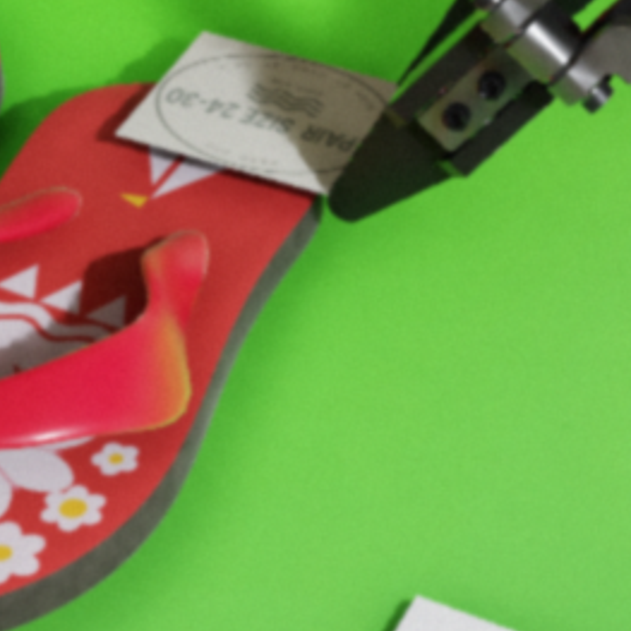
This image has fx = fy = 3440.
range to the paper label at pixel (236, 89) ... 0.697 meters
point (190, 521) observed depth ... 0.636 meters
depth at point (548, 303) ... 0.672 meters
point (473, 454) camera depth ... 0.645 meters
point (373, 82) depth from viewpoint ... 0.706 meters
